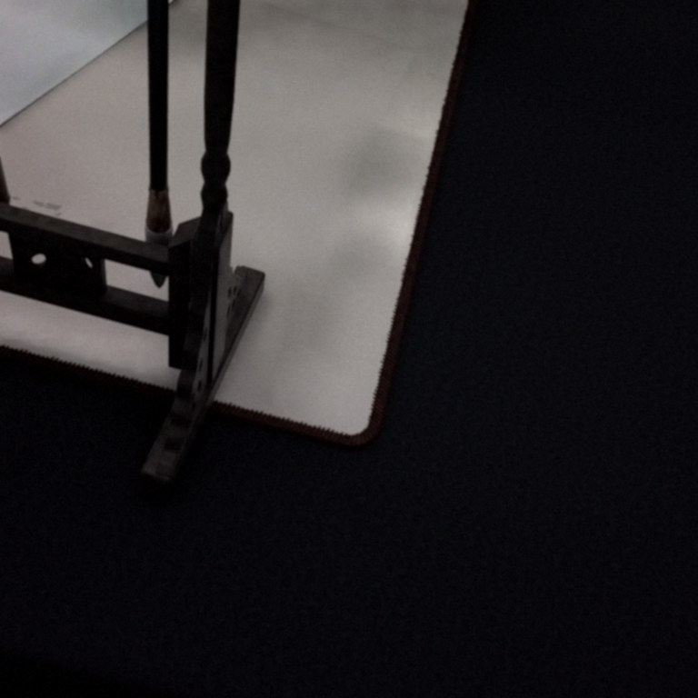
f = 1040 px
The depth of the black hanging brush at pixel (159, 9) is 39.2 cm.
The spot at (591, 243) sits 67.3 cm from the camera.
The estimated distance from the dark brown wooden brush rack at pixel (197, 298) to the black hanging brush at pixel (159, 9) is 13.9 cm.
The dark brown wooden brush rack at pixel (197, 298) is at a depth of 48.4 cm.
The spot at (619, 239) lies at roughly 67.9 cm from the camera.
The spot at (181, 296) appears at a camera distance of 50.0 cm.
